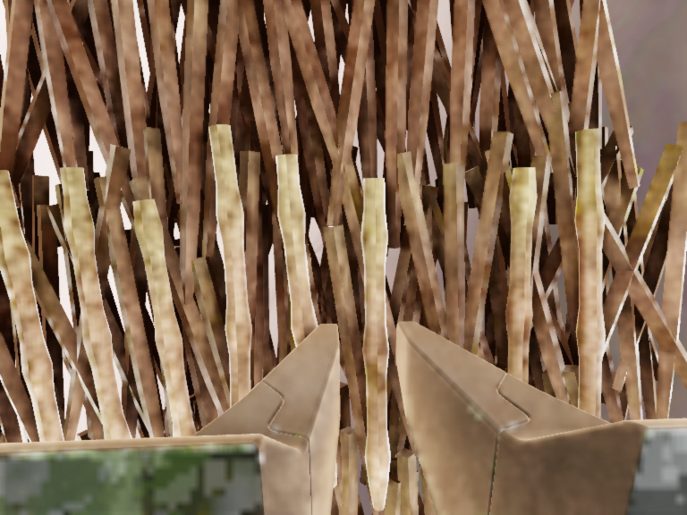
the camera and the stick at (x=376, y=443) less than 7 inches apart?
yes
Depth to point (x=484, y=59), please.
4.7 inches
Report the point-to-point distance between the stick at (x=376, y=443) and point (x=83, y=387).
3.1 inches
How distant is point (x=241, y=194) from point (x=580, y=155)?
3.3 inches
